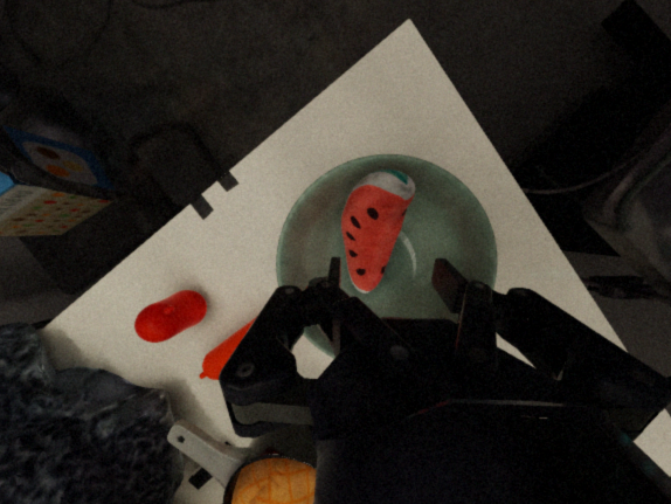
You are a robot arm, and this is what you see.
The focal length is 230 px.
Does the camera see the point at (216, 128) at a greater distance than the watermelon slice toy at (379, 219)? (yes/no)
yes
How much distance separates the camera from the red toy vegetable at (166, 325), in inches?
~9.0 inches
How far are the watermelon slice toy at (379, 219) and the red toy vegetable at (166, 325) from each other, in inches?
~9.0 inches
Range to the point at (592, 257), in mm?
~937 millimetres
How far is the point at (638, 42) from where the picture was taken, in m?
~0.773 metres
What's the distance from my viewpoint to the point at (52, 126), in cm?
~69.0 centimetres
